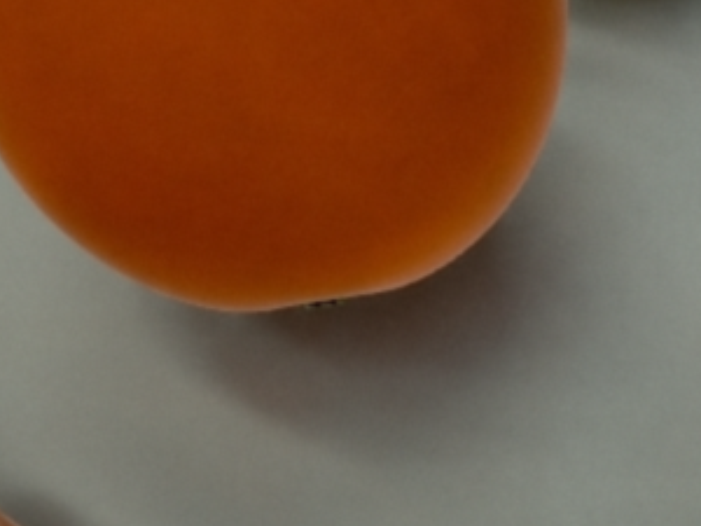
What is the depth value of the orange round fruit at x=239, y=26?

Roughly 67 mm.

Estimate the distance from the camera to pixel x=29, y=80.

Roughly 74 mm.

Give me the direct distance from the orange round fruit at x=239, y=26 to pixel x=321, y=323.

Roughly 63 mm.

which one closer to camera, pixel x=321, y=323 or pixel x=307, y=244?

Pixel x=307, y=244.

Could you estimate how far pixel x=491, y=78 is from the camera?

Roughly 76 mm.

Which lies at a shorter distance from the camera: pixel x=118, y=45 or pixel x=33, y=421?

Pixel x=118, y=45.

